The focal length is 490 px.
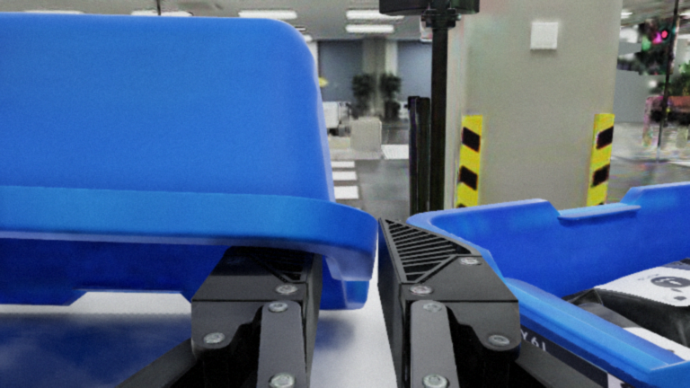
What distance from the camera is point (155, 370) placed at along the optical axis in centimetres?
8.6

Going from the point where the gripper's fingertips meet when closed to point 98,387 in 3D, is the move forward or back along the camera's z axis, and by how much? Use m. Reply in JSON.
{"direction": "forward", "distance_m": 0.076}

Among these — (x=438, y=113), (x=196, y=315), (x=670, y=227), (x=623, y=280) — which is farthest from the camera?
(x=438, y=113)

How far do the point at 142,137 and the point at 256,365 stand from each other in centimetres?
7.0

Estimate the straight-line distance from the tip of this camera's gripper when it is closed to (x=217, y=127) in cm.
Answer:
6.6

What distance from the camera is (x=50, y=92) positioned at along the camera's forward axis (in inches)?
5.41

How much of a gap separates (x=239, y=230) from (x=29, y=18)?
0.107 meters

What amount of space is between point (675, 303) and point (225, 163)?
24.6cm

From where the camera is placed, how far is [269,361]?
0.077 metres

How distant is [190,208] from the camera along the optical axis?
0.110m

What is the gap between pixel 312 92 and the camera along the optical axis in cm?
15.0

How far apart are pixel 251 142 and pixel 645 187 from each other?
33.1cm

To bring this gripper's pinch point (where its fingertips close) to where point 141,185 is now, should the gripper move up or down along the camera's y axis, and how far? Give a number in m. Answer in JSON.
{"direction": "up", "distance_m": 0.023}

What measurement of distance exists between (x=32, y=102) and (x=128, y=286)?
0.222 meters

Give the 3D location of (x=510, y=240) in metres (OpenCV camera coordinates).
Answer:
(0.100, 0.028, 0.294)

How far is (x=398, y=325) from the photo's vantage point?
11.1 centimetres

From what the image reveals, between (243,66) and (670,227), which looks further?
(670,227)

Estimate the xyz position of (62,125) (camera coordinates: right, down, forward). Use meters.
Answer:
(-0.077, -0.019, 0.133)

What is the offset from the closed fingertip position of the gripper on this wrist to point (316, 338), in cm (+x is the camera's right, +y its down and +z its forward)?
(-1.9, 6.8, 12.6)

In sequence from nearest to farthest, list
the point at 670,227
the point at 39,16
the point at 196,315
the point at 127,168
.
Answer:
the point at 196,315
the point at 127,168
the point at 39,16
the point at 670,227

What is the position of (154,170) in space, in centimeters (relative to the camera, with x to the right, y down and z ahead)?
(-5.0, -0.6, 12.7)

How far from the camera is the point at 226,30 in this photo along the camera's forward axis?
0.492ft

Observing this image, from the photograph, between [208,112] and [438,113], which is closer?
[208,112]

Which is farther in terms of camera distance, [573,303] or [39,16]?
[573,303]

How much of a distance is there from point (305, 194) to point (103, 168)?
2.08 inches

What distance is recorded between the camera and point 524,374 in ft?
0.281

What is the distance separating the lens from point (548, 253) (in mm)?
307
